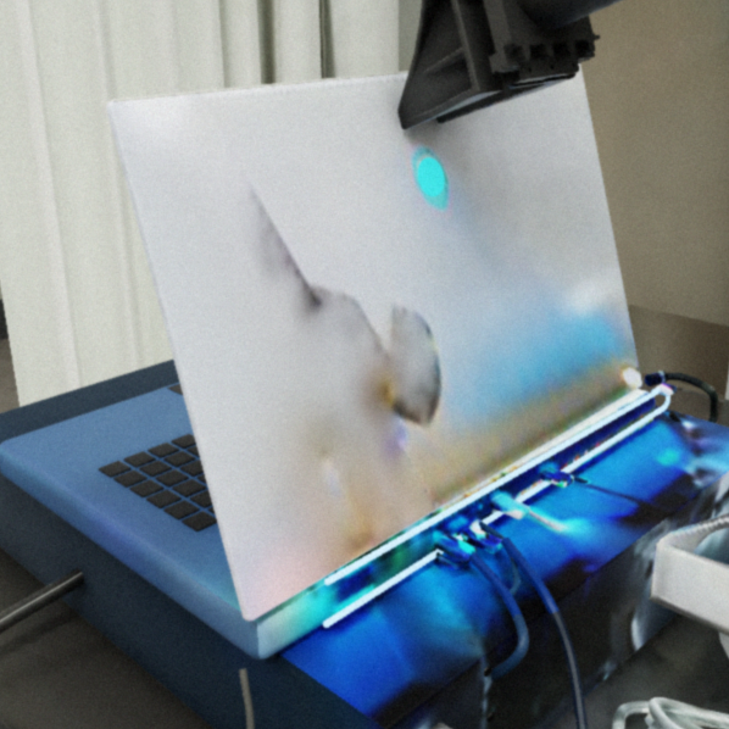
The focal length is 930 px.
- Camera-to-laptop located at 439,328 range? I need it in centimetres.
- That's 55.7 cm.
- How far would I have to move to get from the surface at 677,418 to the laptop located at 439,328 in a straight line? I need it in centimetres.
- About 27.4 cm.
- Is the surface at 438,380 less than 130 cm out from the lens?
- Yes.
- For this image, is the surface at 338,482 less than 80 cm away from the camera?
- Yes.
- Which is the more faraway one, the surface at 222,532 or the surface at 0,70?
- The surface at 0,70 sits farther back.
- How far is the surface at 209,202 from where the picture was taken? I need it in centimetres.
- I'd say 44.3 cm.
